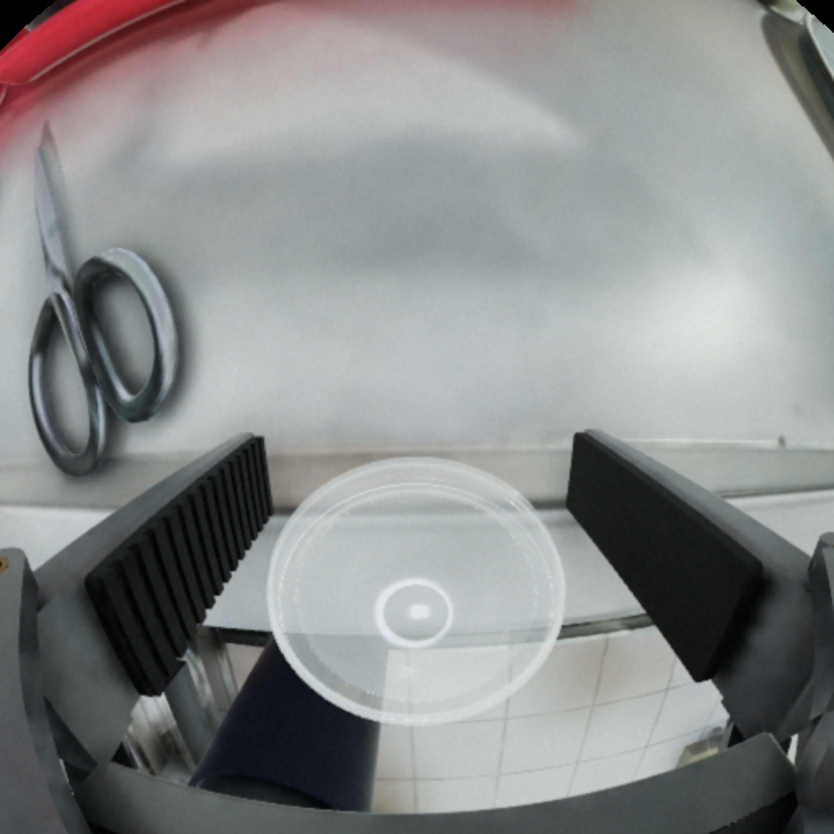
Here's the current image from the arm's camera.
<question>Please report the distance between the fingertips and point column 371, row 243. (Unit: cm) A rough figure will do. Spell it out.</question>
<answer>Seven centimetres</answer>
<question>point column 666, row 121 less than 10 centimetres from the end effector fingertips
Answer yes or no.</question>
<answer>No</answer>
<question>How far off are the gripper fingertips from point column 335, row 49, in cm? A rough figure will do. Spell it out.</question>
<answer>Sixteen centimetres</answer>
